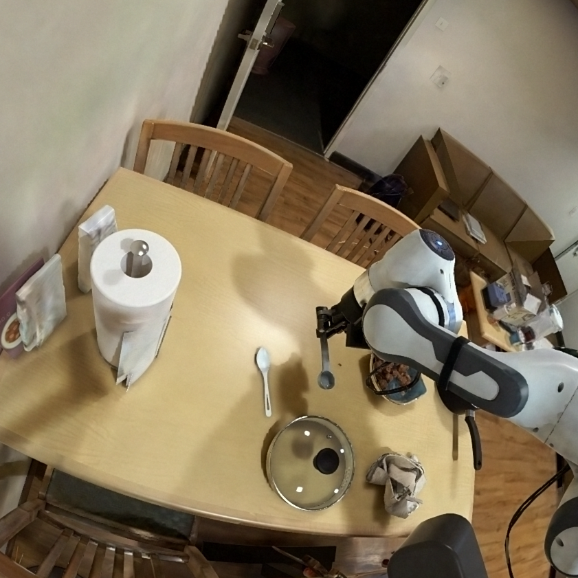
What is the depth value of the wooden chair at [364, 205] (m)? Leave out the unit.

1.110

Is the distance from the camera to the surface at [80, 8] smaller than the distance from the camera to the glass lid at [315, 478]?

Yep.

What distance separates the surface at [293, 194] from the camera (m)? Leave out the unit.

2.350

Which lies at a shorter distance from the camera: the paper towel roll at [137, 328] or the surface at [391, 559]?

surface at [391, 559]

